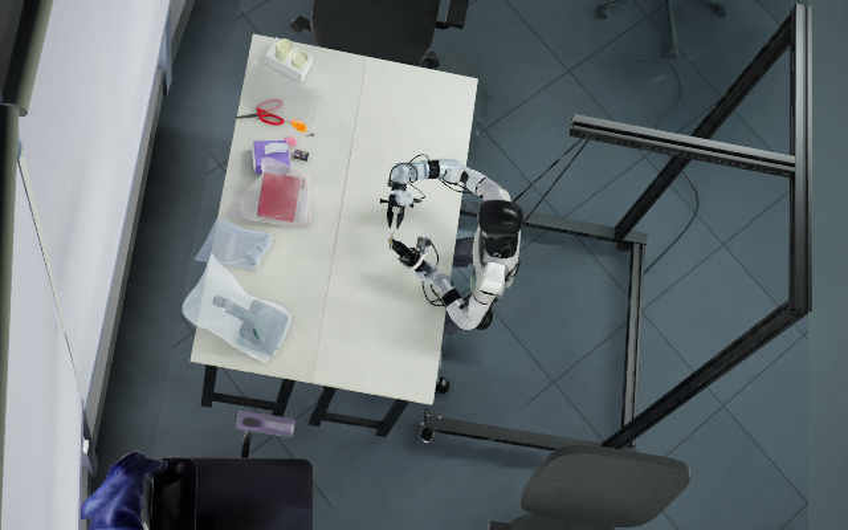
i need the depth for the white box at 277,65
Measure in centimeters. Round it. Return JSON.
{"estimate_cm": 467}

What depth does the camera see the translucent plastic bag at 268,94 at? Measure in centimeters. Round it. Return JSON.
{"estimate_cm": 464}

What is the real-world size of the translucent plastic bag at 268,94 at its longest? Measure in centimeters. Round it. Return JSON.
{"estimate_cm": 25}

